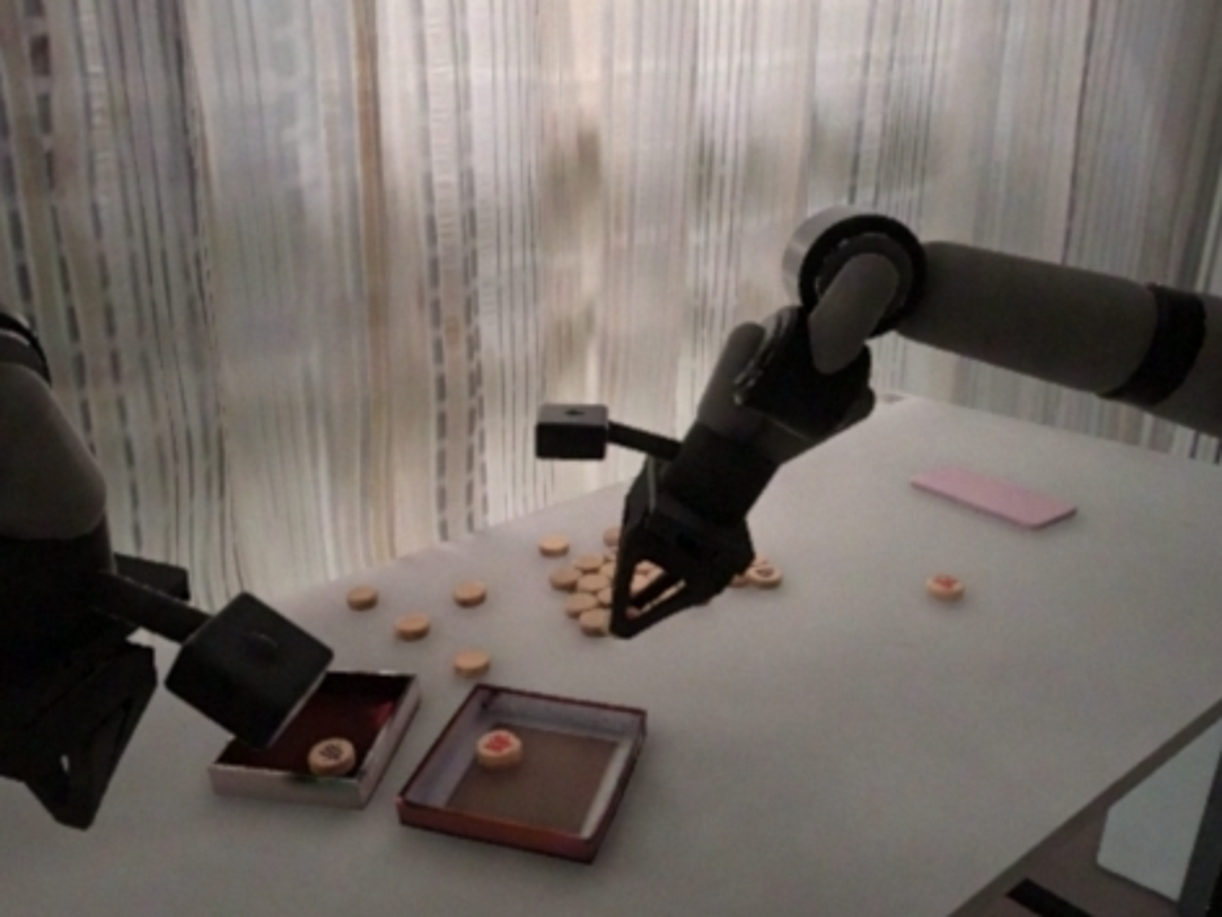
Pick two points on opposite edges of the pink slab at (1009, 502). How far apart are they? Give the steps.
True span ≈ 13.6 cm
Opposite edges: (924, 471), (1061, 521)
Span in the image = √((1061 − 924)² + (521 − 471)²) = 146 px
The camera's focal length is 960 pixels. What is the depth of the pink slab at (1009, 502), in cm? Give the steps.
Distance from the camera = focal length × true span / span in the image = 960 × 13.6 / 146 = 89.4 cm
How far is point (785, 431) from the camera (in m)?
0.526
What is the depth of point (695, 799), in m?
0.550
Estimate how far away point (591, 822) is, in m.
0.536
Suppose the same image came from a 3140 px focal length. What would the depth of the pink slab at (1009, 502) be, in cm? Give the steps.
Distance from the camera = focal length × true span / span in the image = 3140 × 13.6 / 146 = 292.5 cm
